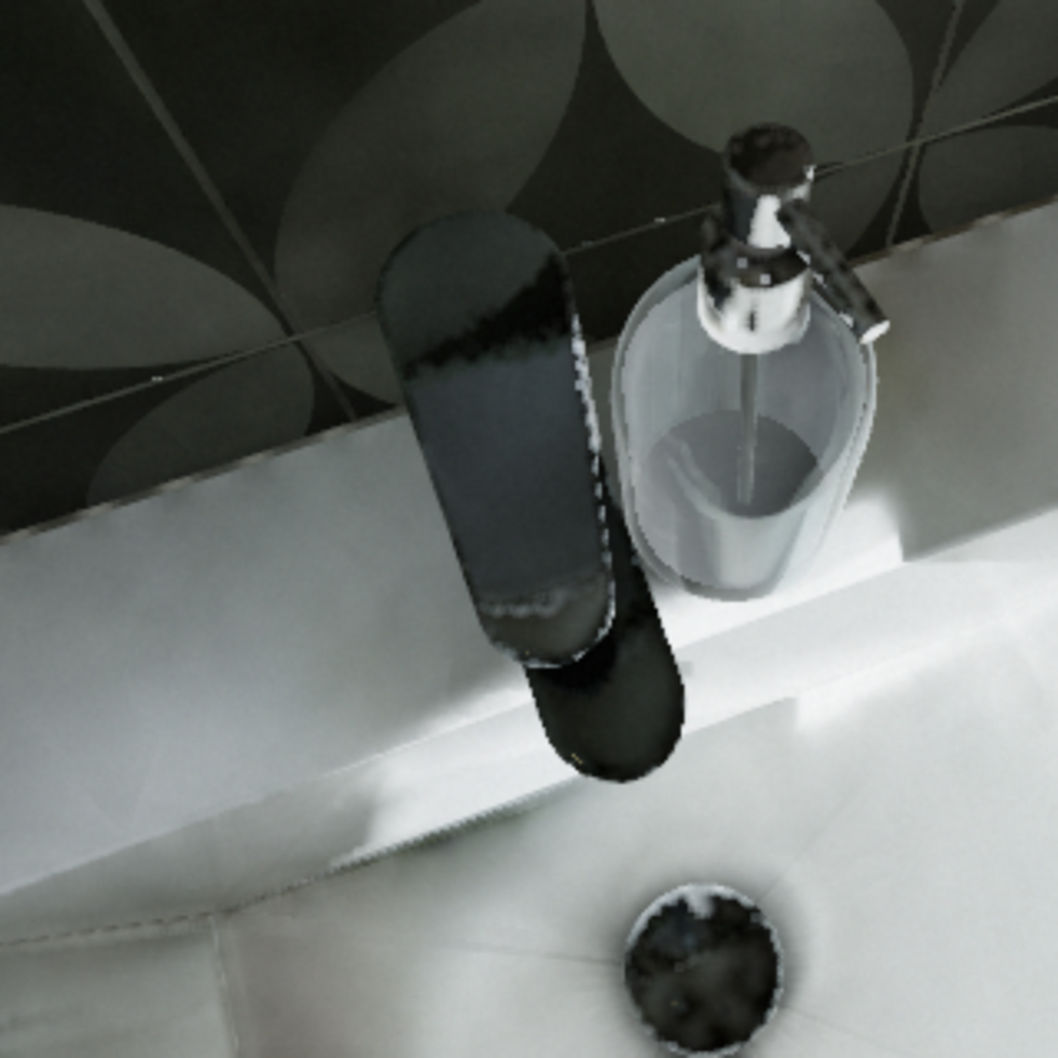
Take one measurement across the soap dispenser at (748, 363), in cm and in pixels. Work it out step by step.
True size ≈ 7.1 cm
Edge pixels: (628, 319), (873, 409)
Apparent size = √((873 − 628)² + (409 − 319)²) = 261 px
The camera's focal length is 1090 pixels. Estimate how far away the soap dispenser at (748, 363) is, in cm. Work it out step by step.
Distance from the camera = focal length × true size / apparent size = 1090 × 7.1 / 261 = 29.7 cm
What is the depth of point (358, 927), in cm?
47.5
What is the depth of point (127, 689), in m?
0.381
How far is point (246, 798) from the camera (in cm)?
36.8
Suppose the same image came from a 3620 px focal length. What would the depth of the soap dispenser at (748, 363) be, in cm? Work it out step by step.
Distance from the camera = focal length × true size / apparent size = 3620 × 7.1 / 261 = 98.5 cm
